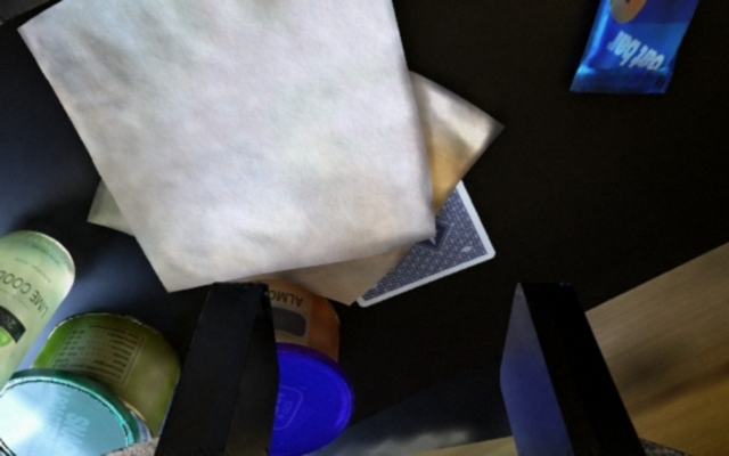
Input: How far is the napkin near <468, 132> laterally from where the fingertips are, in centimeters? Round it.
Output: right 5 cm
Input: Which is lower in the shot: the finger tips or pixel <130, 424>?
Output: pixel <130, 424>
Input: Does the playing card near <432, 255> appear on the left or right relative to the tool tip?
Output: right
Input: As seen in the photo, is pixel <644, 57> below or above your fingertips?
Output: above
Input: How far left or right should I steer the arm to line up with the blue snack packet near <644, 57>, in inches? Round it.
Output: right 5 in
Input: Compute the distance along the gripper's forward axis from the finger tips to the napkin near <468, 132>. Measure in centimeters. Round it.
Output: 21 cm
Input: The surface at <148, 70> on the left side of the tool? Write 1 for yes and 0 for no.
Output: 1
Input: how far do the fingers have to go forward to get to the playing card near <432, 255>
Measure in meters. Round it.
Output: 0.21 m
